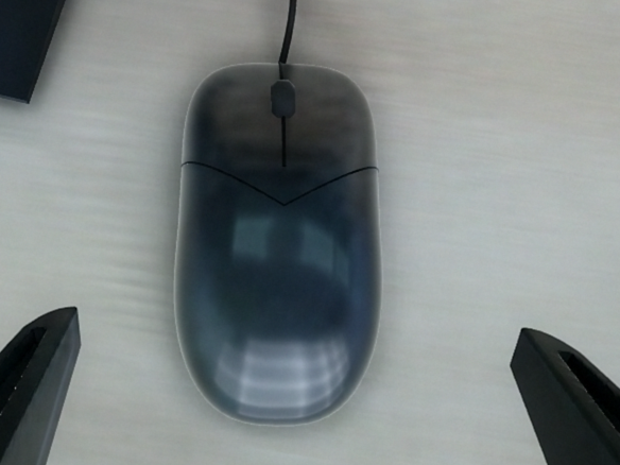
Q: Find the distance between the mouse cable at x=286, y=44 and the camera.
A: The range from the camera to the mouse cable at x=286, y=44 is 0.20 m.
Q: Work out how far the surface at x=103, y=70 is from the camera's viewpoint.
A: The range from the camera to the surface at x=103, y=70 is 0.19 m.
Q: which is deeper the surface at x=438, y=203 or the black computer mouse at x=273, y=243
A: Of the surface at x=438, y=203 and the black computer mouse at x=273, y=243, the one farther from the camera is the surface at x=438, y=203.
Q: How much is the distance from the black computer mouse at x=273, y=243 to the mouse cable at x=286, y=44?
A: As the crow flies, the black computer mouse at x=273, y=243 to the mouse cable at x=286, y=44 is 0.07 m.
